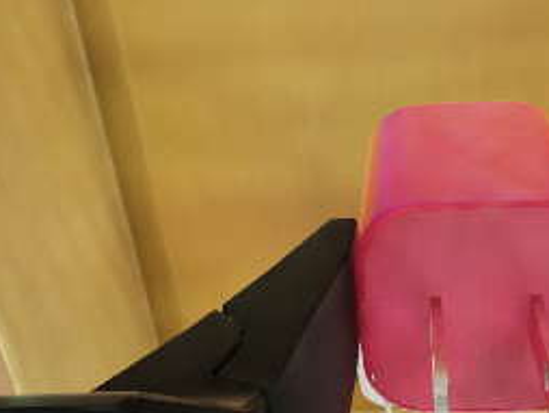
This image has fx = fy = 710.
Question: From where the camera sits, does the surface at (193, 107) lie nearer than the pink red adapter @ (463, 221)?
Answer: no

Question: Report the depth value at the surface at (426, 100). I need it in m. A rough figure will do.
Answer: 0.19 m

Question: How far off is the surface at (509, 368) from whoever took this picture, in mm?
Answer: 93 mm

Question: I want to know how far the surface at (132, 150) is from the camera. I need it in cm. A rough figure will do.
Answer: 21 cm

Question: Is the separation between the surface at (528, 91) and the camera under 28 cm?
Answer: yes

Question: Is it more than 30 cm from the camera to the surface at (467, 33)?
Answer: no

